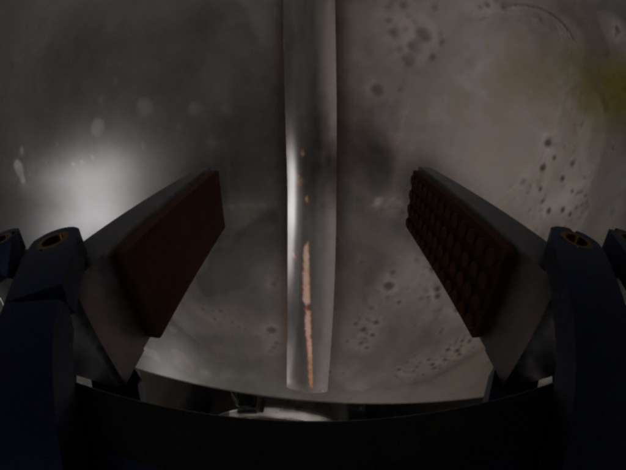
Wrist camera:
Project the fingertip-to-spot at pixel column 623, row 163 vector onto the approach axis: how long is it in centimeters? 1.2 cm.
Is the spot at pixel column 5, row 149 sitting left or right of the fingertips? Left.
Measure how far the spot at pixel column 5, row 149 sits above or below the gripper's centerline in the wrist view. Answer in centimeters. Up: 3.1 cm.
